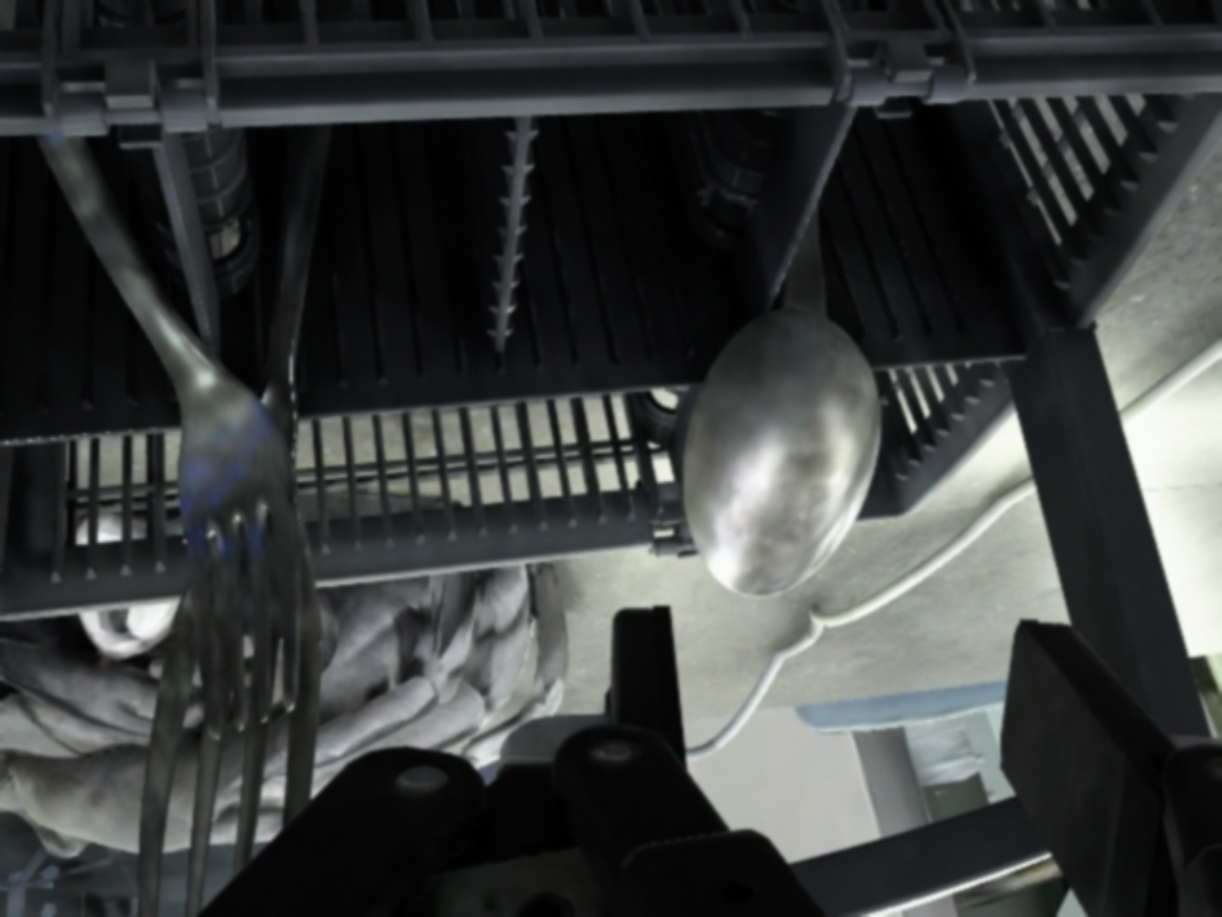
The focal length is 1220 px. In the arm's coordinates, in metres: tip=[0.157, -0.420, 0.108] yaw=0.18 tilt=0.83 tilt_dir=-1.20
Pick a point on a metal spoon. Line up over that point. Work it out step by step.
Metal spoon: pixel (778, 402)
Going straight down, the gripper lands: above the image
Gap right in the image ≈ 0.010 m
Gap up in the image ≈ -0.026 m
Image right, in the arm's axes = (cos(yaw), sin(yaw)) = (cos(0.18), sin(0.18)) = (0.984, 0.179)
Image up, in the arm's axes = (-sin(yaw), cos(yaw)) = (-0.179, 0.984)
Move = gap right · image right + gap up · image up = 0.010 · (0.984, 0.179) + (-0.026) · (-0.179, 0.984) = (0.014, -0.024) m
Goal = tip + move = (0.157, -0.420) + (0.014, -0.024) = (0.171, -0.444) m
Length of the move = √(0.014² + (-0.024)²) = 0.028 m
Lined up before the move (within 0.02 m)? 0.028 ≥ 0.02, so no
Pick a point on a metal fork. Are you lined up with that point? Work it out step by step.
Metal fork: pixel (218, 428)
Going straight down, the gripper lands: above the image
Gap right in the image ≈ -0.085 m
Gap up in the image ≈ -0.017 m
Image right, in the arm's axes = (cos(yaw), sin(yaw)) = (cos(0.18), sin(0.18)) = (0.984, 0.179)
Image up, in the arm's axes = (-sin(yaw), cos(yaw)) = (-0.179, 0.984)
Move = gap right · image right + gap up · image up = -0.085 · (0.984, 0.179) + (-0.017) · (-0.179, 0.984) = (-0.081, -0.032) m
Goal = tip + move = (0.157, -0.420) + (-0.081, -0.032) = (0.076, -0.452) m
Length of the move = √((-0.081)² + (-0.032)²) = 0.087 m
Lined up (within 0.02 m)? 0.087 ≥ 0.02, so no
